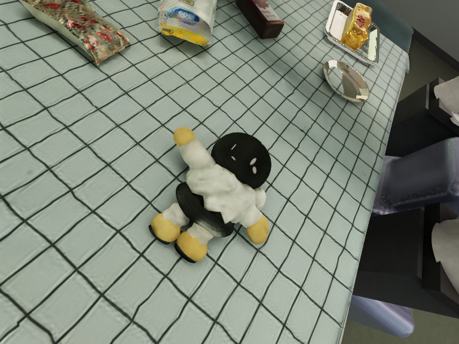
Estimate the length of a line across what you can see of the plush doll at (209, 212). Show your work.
True size ≈ 13.2 cm
Opposite edges: (206, 253), (216, 141)
Size in pixels = sqrt((216 - 206)^2 + (253 - 141)^2) = 112 px
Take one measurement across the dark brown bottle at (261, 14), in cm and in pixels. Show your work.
True size ≈ 6.0 cm
Opposite edges: (249, 23), (271, 7)
Size in pixels = sqrt((271 - 249)^2 + (23 - 7)^2) = 27 px
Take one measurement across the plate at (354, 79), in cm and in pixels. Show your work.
True size ≈ 13.4 cm
Opposite edges: (326, 61), (365, 100)
Size in pixels = sqrt((365 - 326)^2 + (100 - 61)^2) = 55 px
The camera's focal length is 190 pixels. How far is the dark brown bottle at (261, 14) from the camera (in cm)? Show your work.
Distance = focal length * true size / size in pixels = 190 * 6.0 / 27 = 42.2 cm
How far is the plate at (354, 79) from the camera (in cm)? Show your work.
Distance = focal length * true size / size in pixels = 190 * 13.4 / 55 = 46.3 cm
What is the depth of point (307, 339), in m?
0.232
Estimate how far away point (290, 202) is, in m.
0.298
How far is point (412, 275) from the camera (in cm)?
32.5
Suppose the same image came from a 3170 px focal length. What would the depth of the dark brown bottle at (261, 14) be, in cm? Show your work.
Distance = focal length * true size / size in pixels = 3170 * 6.0 / 27 = 704.4 cm
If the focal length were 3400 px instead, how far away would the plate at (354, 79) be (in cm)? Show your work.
Distance = focal length * true size / size in pixels = 3400 * 13.4 / 55 = 828.4 cm
